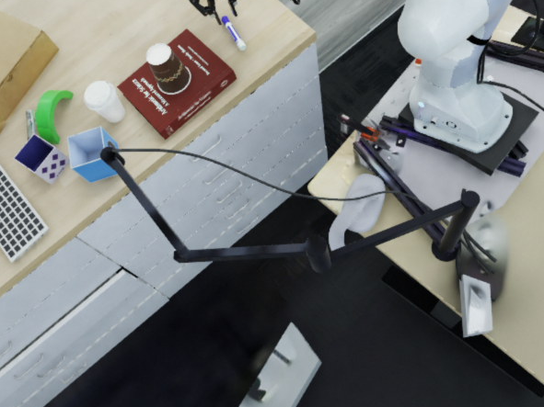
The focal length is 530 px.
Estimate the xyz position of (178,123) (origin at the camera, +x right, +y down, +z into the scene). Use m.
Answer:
(-0.233, -0.199, 1.306)

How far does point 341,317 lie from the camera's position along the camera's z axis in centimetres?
195.4

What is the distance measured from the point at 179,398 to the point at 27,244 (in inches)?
37.88

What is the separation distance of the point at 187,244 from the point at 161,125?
577 millimetres

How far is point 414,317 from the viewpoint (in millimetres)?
1911

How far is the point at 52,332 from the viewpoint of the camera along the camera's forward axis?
5.064 ft

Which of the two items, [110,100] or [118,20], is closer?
[110,100]

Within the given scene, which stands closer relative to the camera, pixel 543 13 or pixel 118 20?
pixel 118 20

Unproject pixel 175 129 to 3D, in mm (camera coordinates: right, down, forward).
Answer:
(-242, -186, 1313)

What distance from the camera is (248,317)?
201.2 cm

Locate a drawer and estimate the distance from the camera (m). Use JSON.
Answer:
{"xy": [202, 241], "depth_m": 1.821}

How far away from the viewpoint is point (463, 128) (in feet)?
3.733

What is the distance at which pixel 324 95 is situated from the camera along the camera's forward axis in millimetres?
2295

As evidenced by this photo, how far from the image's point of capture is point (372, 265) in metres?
2.001

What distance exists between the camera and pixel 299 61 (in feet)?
4.616

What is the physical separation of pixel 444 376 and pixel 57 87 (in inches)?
60.79

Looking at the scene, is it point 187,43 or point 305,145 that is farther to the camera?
point 305,145

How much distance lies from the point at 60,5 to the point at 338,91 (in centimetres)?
118.2

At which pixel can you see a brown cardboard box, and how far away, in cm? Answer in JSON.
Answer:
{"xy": [12, 49], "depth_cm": 140.0}
